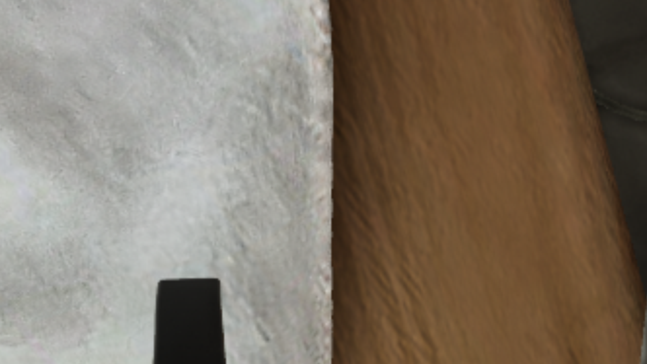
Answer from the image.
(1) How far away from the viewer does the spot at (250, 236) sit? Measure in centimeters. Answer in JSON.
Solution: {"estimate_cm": 26.2}
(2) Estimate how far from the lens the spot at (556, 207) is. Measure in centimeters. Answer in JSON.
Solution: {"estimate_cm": 28.5}
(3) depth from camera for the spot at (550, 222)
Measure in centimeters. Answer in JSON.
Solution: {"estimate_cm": 28.6}
